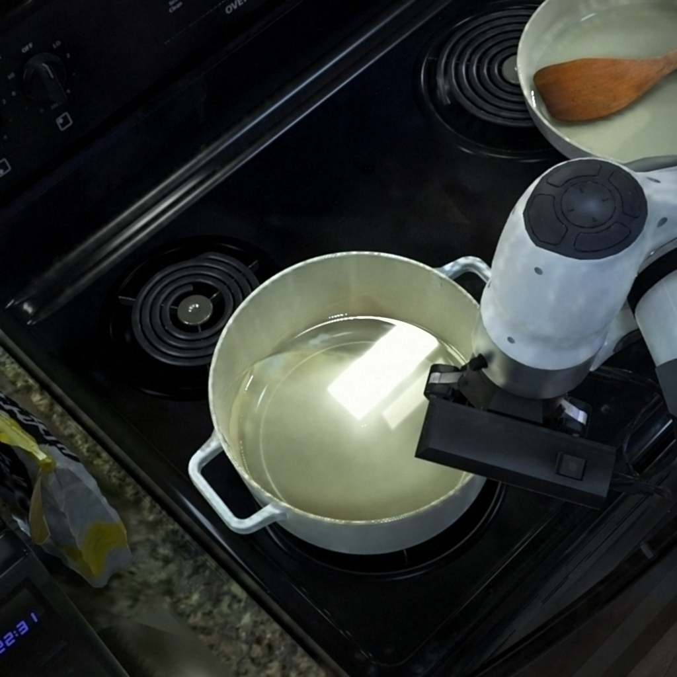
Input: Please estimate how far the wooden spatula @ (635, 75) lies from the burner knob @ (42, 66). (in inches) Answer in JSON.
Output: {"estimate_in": 24.0}
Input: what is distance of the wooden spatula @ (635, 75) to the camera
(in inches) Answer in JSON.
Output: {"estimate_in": 51.4}
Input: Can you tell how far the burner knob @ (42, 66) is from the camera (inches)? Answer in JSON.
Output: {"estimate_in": 43.0}
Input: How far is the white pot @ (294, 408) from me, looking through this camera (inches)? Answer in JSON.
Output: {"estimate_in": 42.9}
